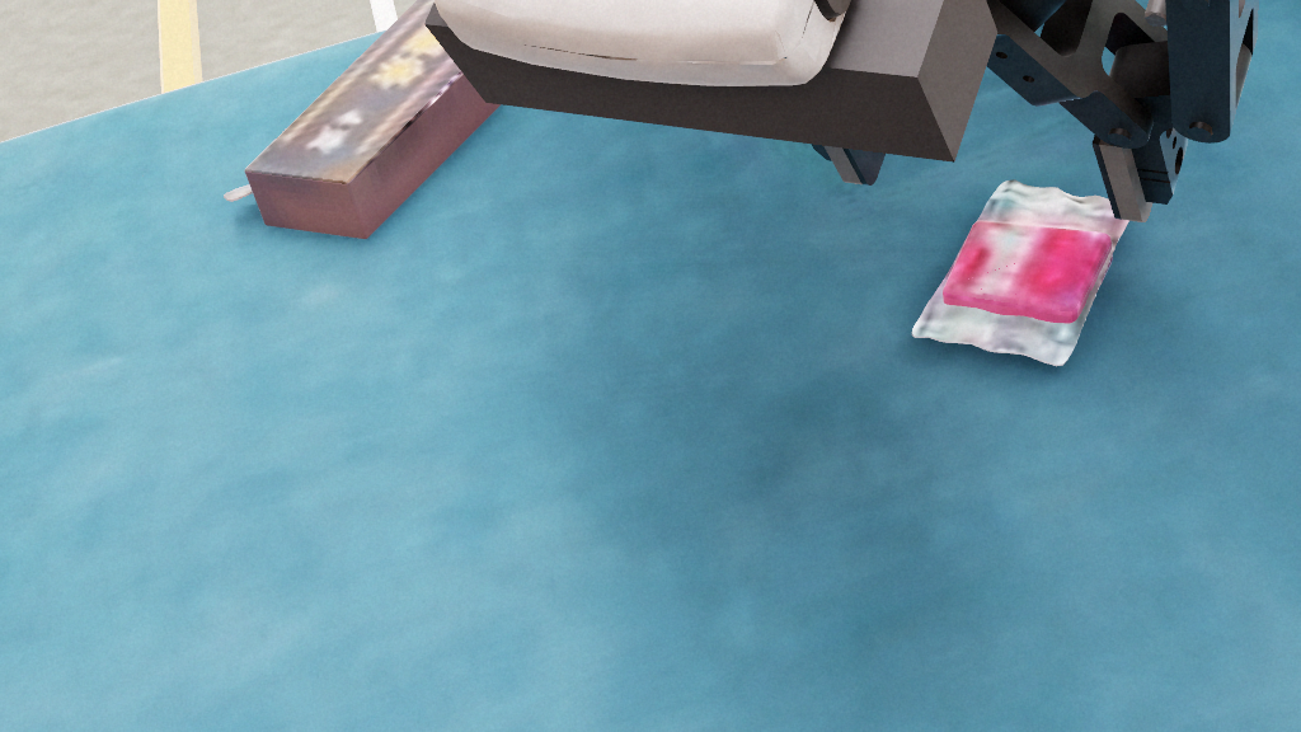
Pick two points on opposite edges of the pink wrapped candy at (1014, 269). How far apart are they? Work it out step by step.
Real size ≈ 3.9 cm
Edge pixels: (961, 246), (1092, 303)
Size in the image = √((1092 - 961)² + (303 - 246)²) = 143 px
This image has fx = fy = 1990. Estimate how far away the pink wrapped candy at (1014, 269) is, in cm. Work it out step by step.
Distance = focal length × real size / size in the image = 1990 × 3.9 / 143 = 54.3 cm
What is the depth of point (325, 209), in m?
0.599
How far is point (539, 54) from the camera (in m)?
0.312
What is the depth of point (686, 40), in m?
0.294
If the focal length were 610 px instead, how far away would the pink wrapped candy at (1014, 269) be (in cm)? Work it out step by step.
Distance = focal length × real size / size in the image = 610 × 3.9 / 143 = 16.6 cm
